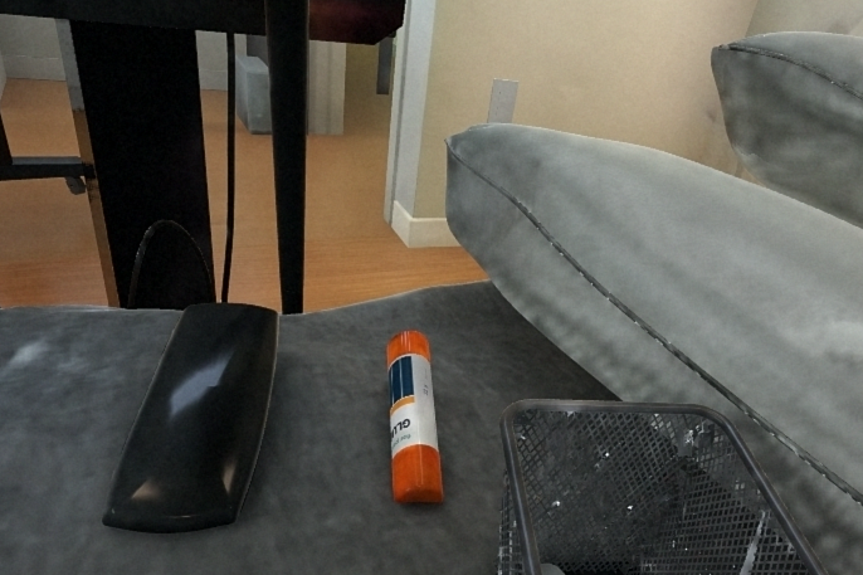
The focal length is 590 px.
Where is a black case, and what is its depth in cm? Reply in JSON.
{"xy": [208, 481], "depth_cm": 28.3}
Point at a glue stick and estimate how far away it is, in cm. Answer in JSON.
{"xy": [403, 359], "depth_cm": 35.4}
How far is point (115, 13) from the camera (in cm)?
50.1
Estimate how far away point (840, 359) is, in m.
0.25
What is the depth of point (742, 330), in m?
0.27
